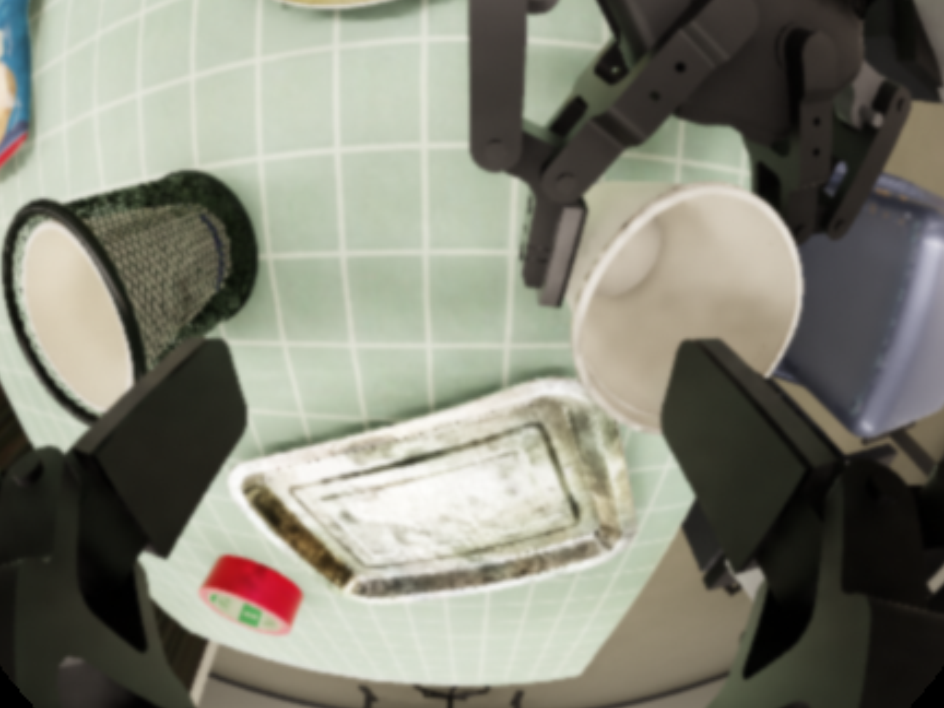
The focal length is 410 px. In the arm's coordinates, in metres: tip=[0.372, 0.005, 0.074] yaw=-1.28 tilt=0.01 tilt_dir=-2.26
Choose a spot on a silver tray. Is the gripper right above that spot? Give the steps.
Silver tray: pixel (503, 525)
Where the gripper would land: (460, 235)
Error right in the image: about 0.027 m
Error up in the image: about -0.199 m
Image right, in the arm's axes = (cos(yaw), sin(yaw)) = (cos(-1.28), sin(-1.28)) = (0.287, -0.958)
Image up, in the arm's axes = (-sin(yaw), cos(yaw)) = (0.958, 0.287)
Move = error right * image right + error up * image up = 0.027 * (0.287, -0.958) + (-0.199) * (0.958, 0.287) = (-0.183, -0.083) m
Goal = tip + move = (0.372, 0.005) + (-0.183, -0.083) = (0.189, -0.078) m
Distance to move = sqrt((-0.183)^2 + (-0.083)^2) = 0.201 m
Lined up (within 0.02 m)? 0.201 >= 0.02, so no
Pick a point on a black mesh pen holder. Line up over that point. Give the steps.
Black mesh pen holder: pixel (223, 197)
Where the gripper would land: (460, 235)
Error right in the image: about -0.110 m
Error up in the image: about 0.026 m
Image right, in the arm's axes = (cos(yaw), sin(yaw)) = (cos(-1.28), sin(-1.28)) = (0.287, -0.958)
Image up, in the arm's axes = (-sin(yaw), cos(yaw)) = (0.958, 0.287)
Move = error right * image right + error up * image up = -0.110 * (0.287, -0.958) + 0.026 * (0.958, 0.287) = (-0.007, 0.113) m
Goal = tip + move = (0.372, 0.005) + (-0.007, 0.113) = (0.365, 0.118) m
Distance to move = sqrt((-0.007)^2 + 0.113^2) = 0.113 m
Lined up already (within 0.02 m)? 0.113 >= 0.02, so no
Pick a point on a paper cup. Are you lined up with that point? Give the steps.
Paper cup: pixel (733, 280)
Where the gripper would land: (460, 235)
Error right in the image: about 0.097 m
Error up in the image: about 0.002 m
Image right, in the arm's axes = (cos(yaw), sin(yaw)) = (cos(-1.28), sin(-1.28)) = (0.287, -0.958)
Image up, in the arm's axes = (-sin(yaw), cos(yaw)) = (0.958, 0.287)
Move = error right * image right + error up * image up = 0.097 * (0.287, -0.958) + 0.002 * (0.958, 0.287) = (0.030, -0.092) m
Goal = tip + move = (0.372, 0.005) + (0.030, -0.092) = (0.402, -0.087) m
Distance to move = sqrt(0.030^2 + (-0.092)^2) = 0.097 m
Lined up (within 0.02 m)? 0.097 >= 0.02, so no
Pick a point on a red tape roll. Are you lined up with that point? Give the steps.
Red tape roll: pixel (274, 608)
Where the gripper would land: (460, 235)
Error right in the image: about -0.175 m
Error up in the image: about -0.313 m
Image right, in the arm's axes = (cos(yaw), sin(yaw)) = (cos(-1.28), sin(-1.28)) = (0.287, -0.958)
Image up, in the arm's axes = (-sin(yaw), cos(yaw)) = (0.958, 0.287)
Move = error right * image right + error up * image up = -0.175 * (0.287, -0.958) + (-0.313) * (0.958, 0.287) = (-0.350, 0.078) m
Goal = tip + move = (0.372, 0.005) + (-0.350, 0.078) = (0.022, 0.083) m
Distance to move = sqrt((-0.350)^2 + 0.078^2) = 0.359 m
Lined up (within 0.02 m)? 0.359 >= 0.02, so no
